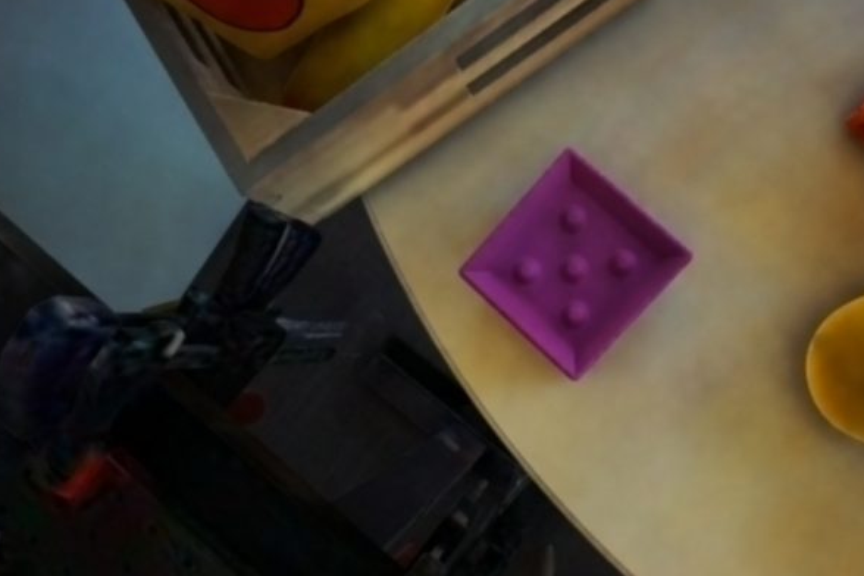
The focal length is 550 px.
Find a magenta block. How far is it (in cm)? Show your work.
Location: (604, 271)
Edge pixels: (515, 327), (632, 200)
Apparent size = √((632 − 515)² + (327 − 200)²) = 173 px
Real size ≈ 5.5 cm
Depth = focal length × real size / apparent size = 550 × 5.5 / 173 = 17.5 cm
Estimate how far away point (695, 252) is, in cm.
22.4
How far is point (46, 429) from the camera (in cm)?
28.6
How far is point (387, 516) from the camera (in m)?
0.663
